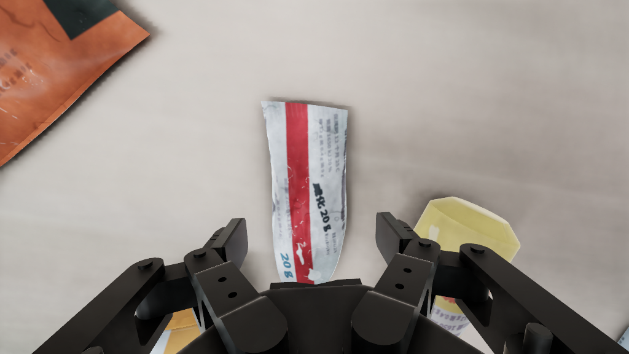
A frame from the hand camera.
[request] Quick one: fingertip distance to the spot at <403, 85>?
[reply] 11.1 cm
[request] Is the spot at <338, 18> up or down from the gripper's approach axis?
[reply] up
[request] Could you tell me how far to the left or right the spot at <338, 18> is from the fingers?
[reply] right 1.8 cm
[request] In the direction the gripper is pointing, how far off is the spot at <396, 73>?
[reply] 3.2 cm
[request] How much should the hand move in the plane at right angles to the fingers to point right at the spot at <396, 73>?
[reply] right 5.7 cm and up 9.4 cm
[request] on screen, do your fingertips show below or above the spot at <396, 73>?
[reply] below
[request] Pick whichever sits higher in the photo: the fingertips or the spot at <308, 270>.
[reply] the fingertips
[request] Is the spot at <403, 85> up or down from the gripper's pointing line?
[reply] up
